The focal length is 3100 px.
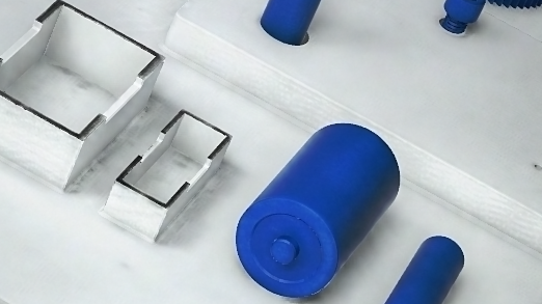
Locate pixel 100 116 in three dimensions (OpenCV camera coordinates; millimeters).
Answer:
(-52, -11, 939)

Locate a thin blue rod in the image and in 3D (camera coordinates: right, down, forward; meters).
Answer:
(411,300), at (0.042, 0.045, 0.930)

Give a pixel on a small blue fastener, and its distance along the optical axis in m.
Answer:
(464, 8), 1.066 m

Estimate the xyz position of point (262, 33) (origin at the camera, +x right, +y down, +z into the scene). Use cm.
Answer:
(-0.3, -3.9, 102.6)

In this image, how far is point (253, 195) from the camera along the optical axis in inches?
38.29

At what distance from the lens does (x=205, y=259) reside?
93.4cm

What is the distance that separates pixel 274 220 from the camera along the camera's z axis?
0.923 metres

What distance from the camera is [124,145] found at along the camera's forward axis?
0.968 metres

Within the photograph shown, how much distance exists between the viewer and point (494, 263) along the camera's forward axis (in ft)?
3.255

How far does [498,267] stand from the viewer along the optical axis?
99.1 cm

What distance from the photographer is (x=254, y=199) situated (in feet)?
3.185

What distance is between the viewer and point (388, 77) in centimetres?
103.4

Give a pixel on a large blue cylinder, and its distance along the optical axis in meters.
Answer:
(352, 173), 0.941 meters

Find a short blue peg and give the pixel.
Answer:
[295,22]
